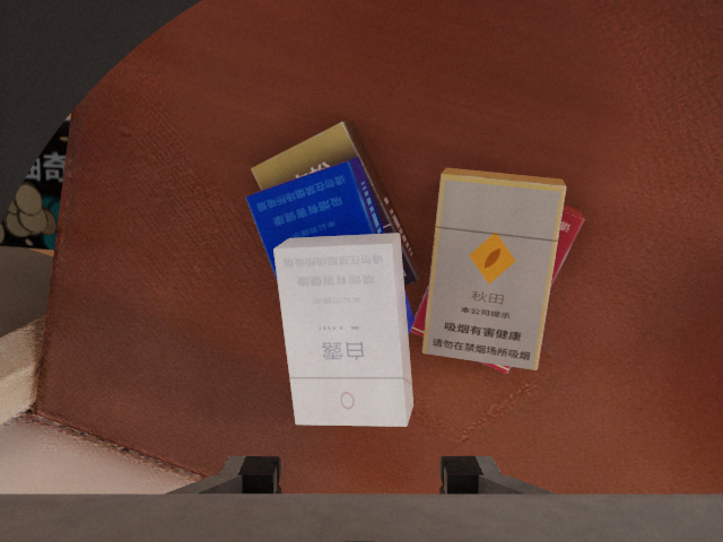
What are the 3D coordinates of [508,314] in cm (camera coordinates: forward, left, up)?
(31.6, -6.9, -2.0)

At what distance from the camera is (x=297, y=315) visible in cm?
31.4

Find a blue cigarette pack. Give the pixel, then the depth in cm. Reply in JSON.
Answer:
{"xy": [277, 215], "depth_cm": 32.7}

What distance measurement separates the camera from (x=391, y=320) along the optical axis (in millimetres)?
304

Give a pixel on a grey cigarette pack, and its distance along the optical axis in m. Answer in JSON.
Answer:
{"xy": [494, 245], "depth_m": 0.309}

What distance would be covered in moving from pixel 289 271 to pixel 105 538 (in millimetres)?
192

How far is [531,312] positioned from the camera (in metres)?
0.313

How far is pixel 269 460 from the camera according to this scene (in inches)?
7.41

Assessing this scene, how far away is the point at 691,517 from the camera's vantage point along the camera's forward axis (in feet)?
0.433

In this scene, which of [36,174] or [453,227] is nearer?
[453,227]

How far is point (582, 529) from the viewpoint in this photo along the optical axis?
0.127 meters

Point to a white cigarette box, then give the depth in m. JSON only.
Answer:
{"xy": [329, 313], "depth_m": 0.310}

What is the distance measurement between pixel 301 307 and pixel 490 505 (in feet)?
0.610

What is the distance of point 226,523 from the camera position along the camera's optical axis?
129mm

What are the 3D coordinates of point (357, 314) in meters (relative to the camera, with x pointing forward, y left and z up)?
(0.307, 0.002, -0.020)

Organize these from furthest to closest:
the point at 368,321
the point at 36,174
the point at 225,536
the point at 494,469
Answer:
the point at 36,174
the point at 368,321
the point at 494,469
the point at 225,536

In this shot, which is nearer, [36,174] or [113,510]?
[113,510]

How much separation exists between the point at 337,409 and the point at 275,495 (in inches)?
7.05

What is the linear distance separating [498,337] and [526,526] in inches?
7.68

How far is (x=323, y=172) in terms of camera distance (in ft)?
1.040
